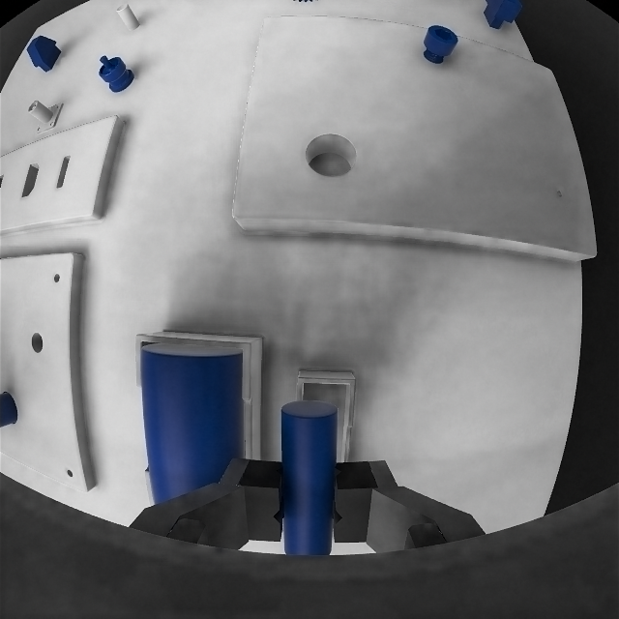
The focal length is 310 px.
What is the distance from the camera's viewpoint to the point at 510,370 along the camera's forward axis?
0.107 m

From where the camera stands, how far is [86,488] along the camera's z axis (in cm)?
10.1

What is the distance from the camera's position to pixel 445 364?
107mm

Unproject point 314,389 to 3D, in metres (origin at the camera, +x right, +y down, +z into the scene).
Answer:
(0.002, 0.028, 0.108)

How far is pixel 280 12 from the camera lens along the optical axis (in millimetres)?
111

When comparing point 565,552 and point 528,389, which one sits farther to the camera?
point 528,389

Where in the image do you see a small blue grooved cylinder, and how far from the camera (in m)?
(115, 67), 0.097 m

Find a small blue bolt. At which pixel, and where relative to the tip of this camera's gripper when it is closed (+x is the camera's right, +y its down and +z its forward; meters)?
(439, 48), offset (0.051, -0.153, 0.003)

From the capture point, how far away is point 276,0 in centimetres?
11.1

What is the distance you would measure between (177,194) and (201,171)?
0.043 ft

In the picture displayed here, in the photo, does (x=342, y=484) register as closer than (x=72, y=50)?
Yes

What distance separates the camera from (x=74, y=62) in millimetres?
114

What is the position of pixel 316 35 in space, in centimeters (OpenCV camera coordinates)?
(0.3, -11.6, 9.7)

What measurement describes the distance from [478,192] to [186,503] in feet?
0.410

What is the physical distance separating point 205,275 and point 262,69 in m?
0.085

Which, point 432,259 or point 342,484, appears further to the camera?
point 432,259

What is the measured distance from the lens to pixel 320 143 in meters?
0.101

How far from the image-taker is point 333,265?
10.9cm

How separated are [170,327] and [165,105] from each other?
101 millimetres

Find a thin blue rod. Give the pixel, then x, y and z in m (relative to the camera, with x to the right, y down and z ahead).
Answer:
[317, 496], at (0.002, 0.048, 0.071)
